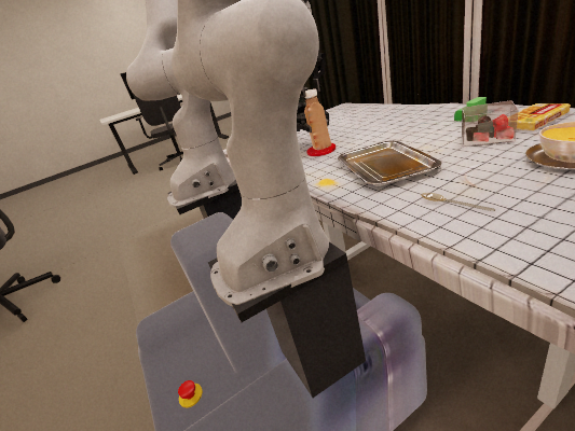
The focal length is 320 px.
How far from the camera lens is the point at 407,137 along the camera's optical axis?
979 mm

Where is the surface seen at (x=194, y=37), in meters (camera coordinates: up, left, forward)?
(0.228, 0.119, 0.402)

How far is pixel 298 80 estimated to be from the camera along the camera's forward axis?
0.37m

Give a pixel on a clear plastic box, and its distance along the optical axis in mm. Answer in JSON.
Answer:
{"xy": [506, 119], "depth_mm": 772}

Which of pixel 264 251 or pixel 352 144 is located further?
pixel 352 144

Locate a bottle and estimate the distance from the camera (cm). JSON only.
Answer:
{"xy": [320, 130], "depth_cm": 100.8}

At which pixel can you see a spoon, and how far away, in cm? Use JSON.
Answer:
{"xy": [437, 196], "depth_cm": 65.1}

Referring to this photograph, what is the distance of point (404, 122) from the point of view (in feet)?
3.68

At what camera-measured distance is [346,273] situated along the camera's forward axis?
1.889 feet

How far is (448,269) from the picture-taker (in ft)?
1.65

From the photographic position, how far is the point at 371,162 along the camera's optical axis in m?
0.88

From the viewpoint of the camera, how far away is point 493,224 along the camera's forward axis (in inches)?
21.27

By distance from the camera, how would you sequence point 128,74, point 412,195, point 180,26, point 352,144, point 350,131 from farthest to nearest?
1. point 350,131
2. point 352,144
3. point 128,74
4. point 412,195
5. point 180,26

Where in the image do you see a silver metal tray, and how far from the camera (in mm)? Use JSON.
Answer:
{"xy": [378, 158], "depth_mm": 889}

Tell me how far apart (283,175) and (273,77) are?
14.8 centimetres

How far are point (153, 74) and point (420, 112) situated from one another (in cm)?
90.4

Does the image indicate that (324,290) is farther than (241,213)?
Yes

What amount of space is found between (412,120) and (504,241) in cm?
73.1

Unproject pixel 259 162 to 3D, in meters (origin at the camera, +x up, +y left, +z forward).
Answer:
(0.075, 0.040, 0.446)

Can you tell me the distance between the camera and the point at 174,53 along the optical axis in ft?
1.50

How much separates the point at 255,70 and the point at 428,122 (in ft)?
2.89
